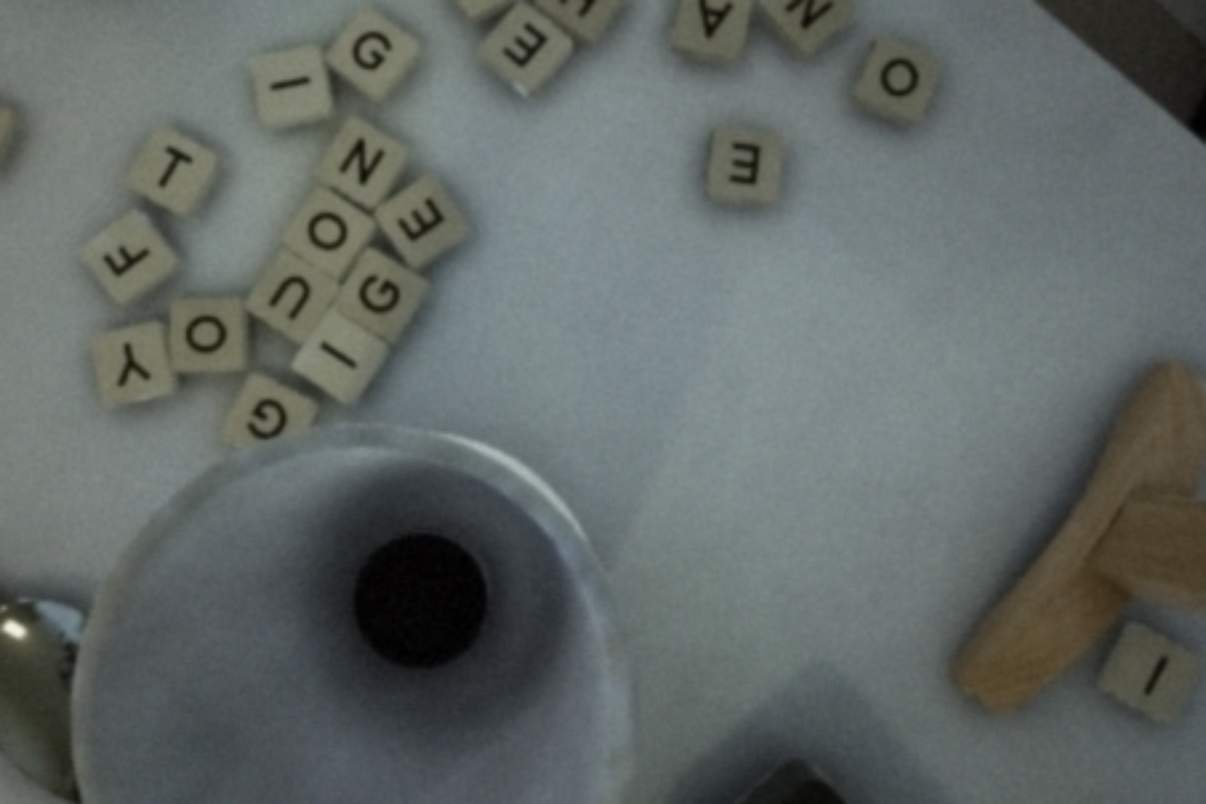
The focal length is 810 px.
breadth of the tile at 304,78	20 mm
the tile at 304,78 depth from viewpoint	220 mm
